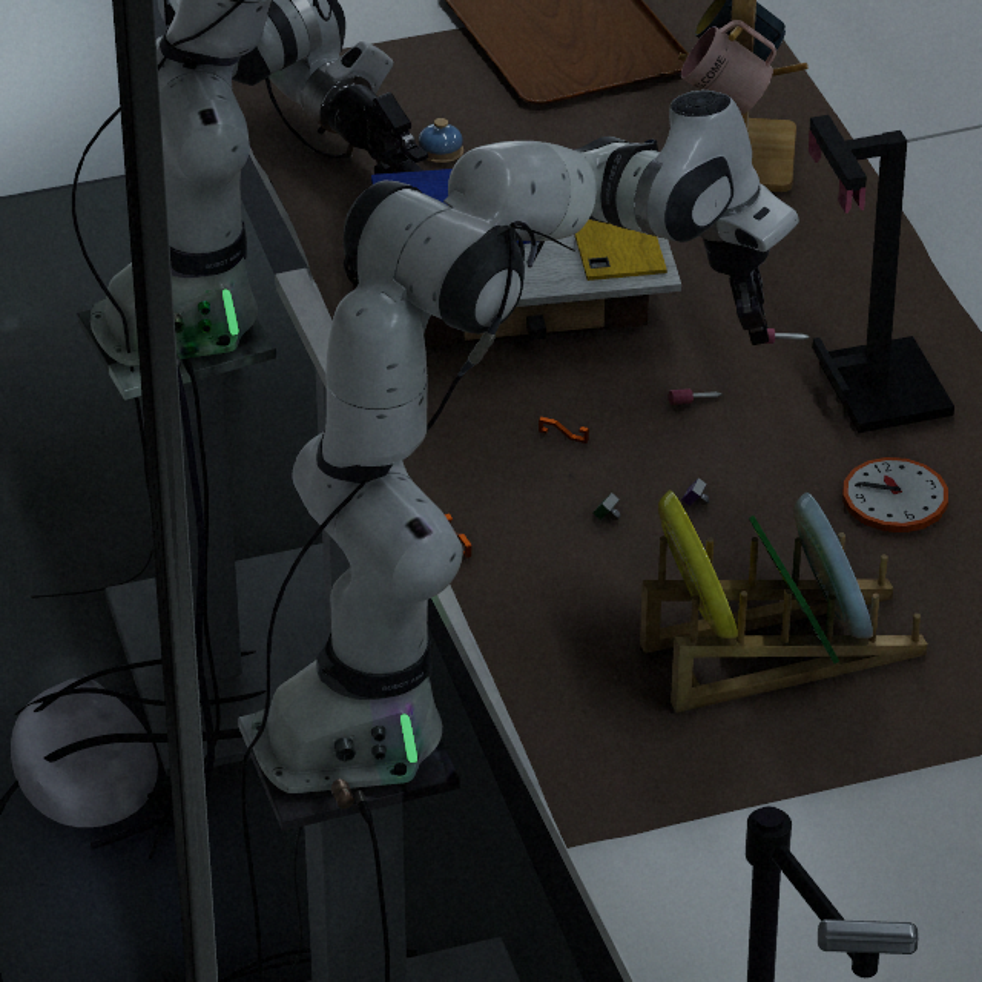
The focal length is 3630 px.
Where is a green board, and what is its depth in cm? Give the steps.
Location: (786, 577)
Edges: (750, 517), (837, 662)
Size in the image = √((837 - 750)² + (662 - 517)²) = 169 px
Real size ≈ 19.7 cm
Depth = focal length · real size / size in the image = 3630 · 19.7 / 169 = 423.1 cm
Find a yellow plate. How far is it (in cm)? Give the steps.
Location: (677, 530)
Edges: (662, 497), (728, 638)
Size in the image = √((728 - 662)² + (638 - 497)²) = 156 px
Real size ≈ 17.5 cm
Depth = focal length · real size / size in the image = 3630 · 17.5 / 156 = 407.2 cm
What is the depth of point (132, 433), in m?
5.736
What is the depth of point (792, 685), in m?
4.211
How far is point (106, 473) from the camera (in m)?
5.662
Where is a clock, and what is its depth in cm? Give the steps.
Location: (879, 502)
Edges: (842, 494), (947, 494)
Size in the image = 947 - 842 = 105 px
Real size ≈ 12.9 cm
Depth = focal length · real size / size in the image = 3630 · 12.9 / 105 = 446.0 cm
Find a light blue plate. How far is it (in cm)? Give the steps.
Location: (843, 585)
Edges: (797, 500), (866, 638)
Size in the image = √((866 - 797)² + (638 - 500)²) = 154 px
Real size ≈ 17.7 cm
Depth = focal length · real size / size in the image = 3630 · 17.7 / 154 = 417.2 cm
